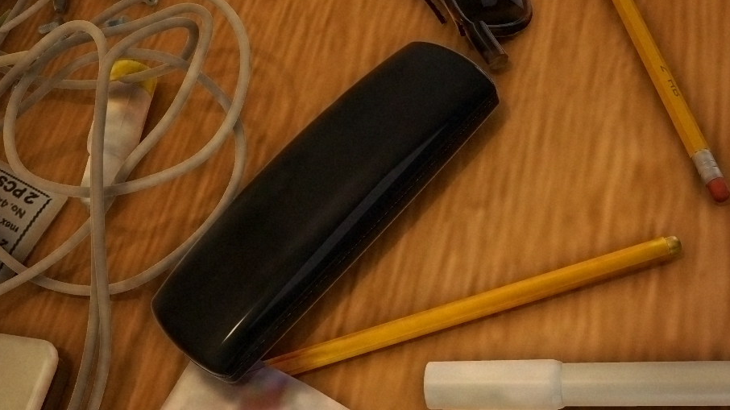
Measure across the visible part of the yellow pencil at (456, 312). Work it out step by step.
Physical size ≈ 15.0 cm
Edge pixels: (275, 368), (681, 243)
Size in the image = sqrt((681 - 275)^2 + (368 - 243)^2) = 425 px
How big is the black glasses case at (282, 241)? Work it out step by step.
Physical size ≈ 15.5 cm
Edge pixels: (179, 350), (461, 54)
Size in the image = sqrt((461 - 179)^2 + (350 - 54)^2) = 409 px
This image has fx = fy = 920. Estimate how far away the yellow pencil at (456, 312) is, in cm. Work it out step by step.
Distance = focal length * physical size / size in the image = 920 * 15.0 / 425 = 32.5 cm
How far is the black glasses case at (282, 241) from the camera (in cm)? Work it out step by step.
Distance = focal length * physical size / size in the image = 920 * 15.5 / 409 = 34.9 cm
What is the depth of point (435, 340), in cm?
33.1
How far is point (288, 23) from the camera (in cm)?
43.7
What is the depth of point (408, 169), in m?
0.34
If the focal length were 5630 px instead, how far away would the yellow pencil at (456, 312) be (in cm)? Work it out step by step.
Distance = focal length * physical size / size in the image = 5630 * 15.0 / 425 = 198.7 cm
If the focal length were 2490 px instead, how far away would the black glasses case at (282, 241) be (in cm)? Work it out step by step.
Distance = focal length * physical size / size in the image = 2490 * 15.5 / 409 = 94.4 cm
